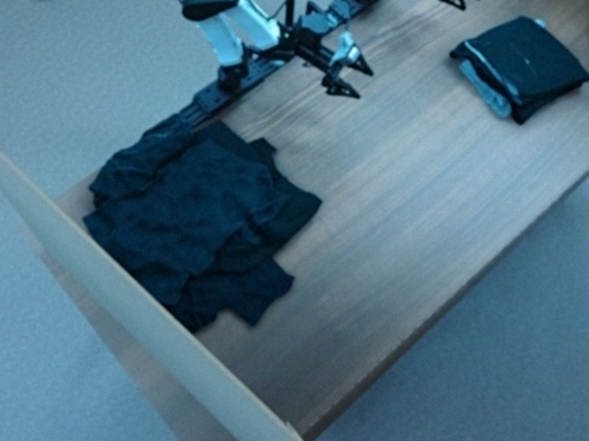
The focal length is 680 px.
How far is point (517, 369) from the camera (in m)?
2.278
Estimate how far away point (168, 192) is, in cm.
165.8
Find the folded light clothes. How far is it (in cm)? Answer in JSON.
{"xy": [503, 108], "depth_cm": 183.3}
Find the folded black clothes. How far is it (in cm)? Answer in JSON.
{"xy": [504, 51], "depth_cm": 185.5}
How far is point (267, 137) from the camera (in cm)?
178.8
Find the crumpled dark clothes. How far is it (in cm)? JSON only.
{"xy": [248, 293], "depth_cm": 158.5}
